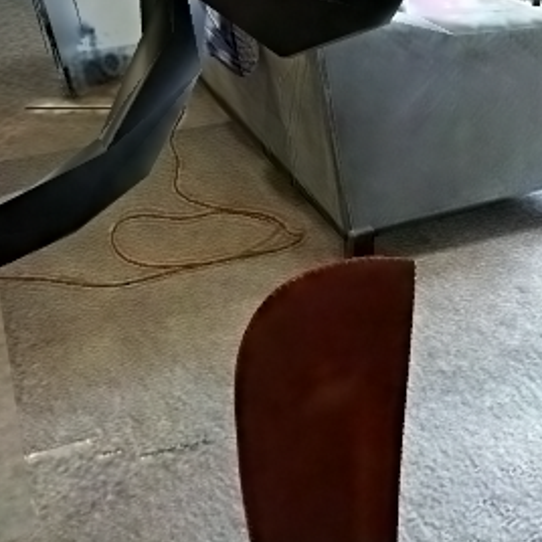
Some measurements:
Please report the distance between the lens and the spot at (x=166, y=23). Answer in inches. Tell me briefly.
Answer:
2.2 in, roughly.
Quick check: how far is the spot at (x=166, y=23) from the utensil @ (x=338, y=437)? Answer in inches. Tell me briefly.
Answer:
Estimated: 4.3 in.
How far is the utensil @ (x=338, y=437) from me, looking through this camera? Answer in inches. Tell me briefly.
Answer:
Around 5.8 in.
Depth-wise, which is further back, the spot at (x=209, y=407) or the spot at (x=312, y=464)? Tell me briefly.
Answer:
The spot at (x=209, y=407) is the more distant one.
How far away from the viewer does the spot at (x=409, y=276) sit? Answer in inches. Tell me briefly.
Answer:
It's 5.6 in away.
